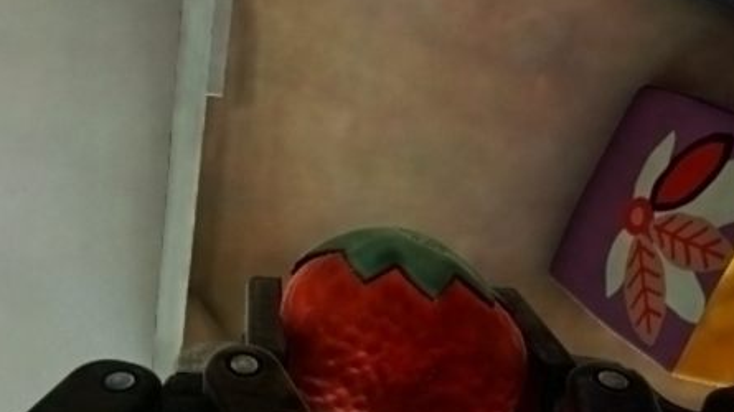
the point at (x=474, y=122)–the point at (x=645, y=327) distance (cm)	8.8
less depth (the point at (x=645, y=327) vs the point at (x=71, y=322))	point at (x=645, y=327)
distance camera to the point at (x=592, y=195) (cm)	29.2
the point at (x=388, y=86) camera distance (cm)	27.3
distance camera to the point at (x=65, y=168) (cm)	26.8
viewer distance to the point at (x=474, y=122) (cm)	28.3
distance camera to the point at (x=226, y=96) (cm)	26.4
